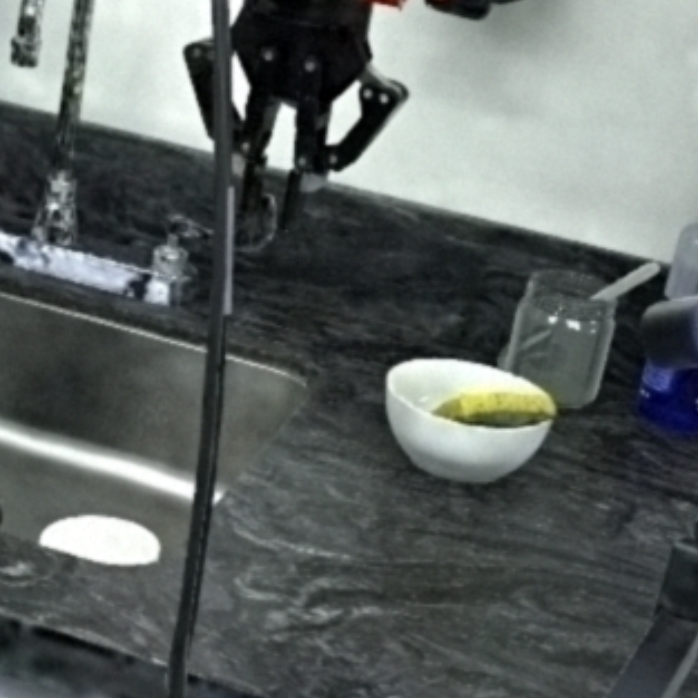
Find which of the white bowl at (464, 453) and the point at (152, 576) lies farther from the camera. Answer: white bowl at (464, 453)
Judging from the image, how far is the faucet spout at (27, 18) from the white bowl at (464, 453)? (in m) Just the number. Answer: 0.44
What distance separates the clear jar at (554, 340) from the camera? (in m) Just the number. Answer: 1.49
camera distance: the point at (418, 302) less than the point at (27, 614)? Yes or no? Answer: no
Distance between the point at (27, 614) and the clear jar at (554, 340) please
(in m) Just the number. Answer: 0.54
